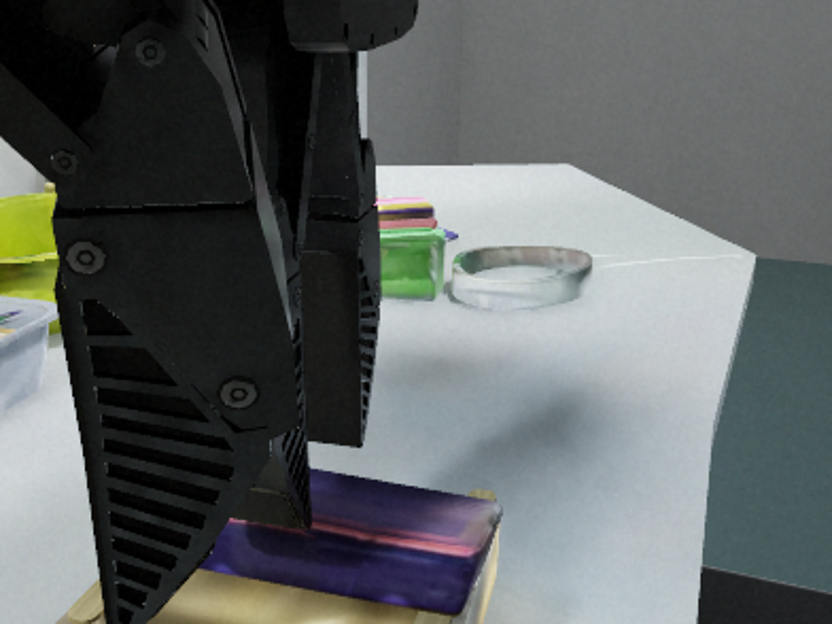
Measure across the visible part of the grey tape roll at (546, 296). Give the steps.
Real span ≈ 8.3 cm
Edges: (452, 278), (592, 278)
Span in the image = 592 - 452 = 140 px
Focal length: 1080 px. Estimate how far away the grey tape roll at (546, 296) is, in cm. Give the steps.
Distance = focal length · real span / span in the image = 1080 · 8.3 / 140 = 64.0 cm
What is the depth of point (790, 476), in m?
1.342
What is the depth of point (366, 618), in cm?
31.1
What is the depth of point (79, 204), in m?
0.124
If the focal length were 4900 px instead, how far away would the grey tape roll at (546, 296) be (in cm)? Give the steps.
Distance = focal length · real span / span in the image = 4900 · 8.3 / 140 = 290.5 cm
